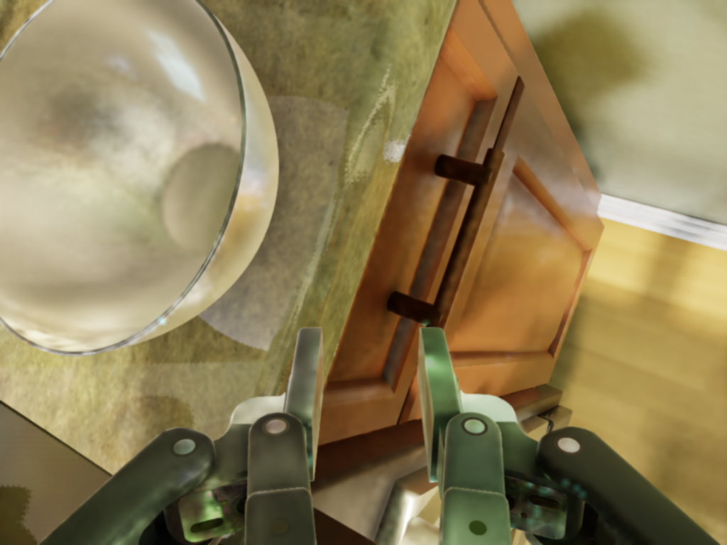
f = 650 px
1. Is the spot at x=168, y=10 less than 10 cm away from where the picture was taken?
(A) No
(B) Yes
A
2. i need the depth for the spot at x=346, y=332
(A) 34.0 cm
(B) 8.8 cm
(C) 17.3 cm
A
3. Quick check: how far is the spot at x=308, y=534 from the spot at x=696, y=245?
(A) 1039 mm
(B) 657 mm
A
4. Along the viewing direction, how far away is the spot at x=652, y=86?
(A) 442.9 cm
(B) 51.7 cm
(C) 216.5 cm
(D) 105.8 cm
B
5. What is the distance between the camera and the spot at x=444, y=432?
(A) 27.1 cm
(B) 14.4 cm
B
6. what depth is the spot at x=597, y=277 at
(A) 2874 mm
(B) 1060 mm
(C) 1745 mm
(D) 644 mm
B
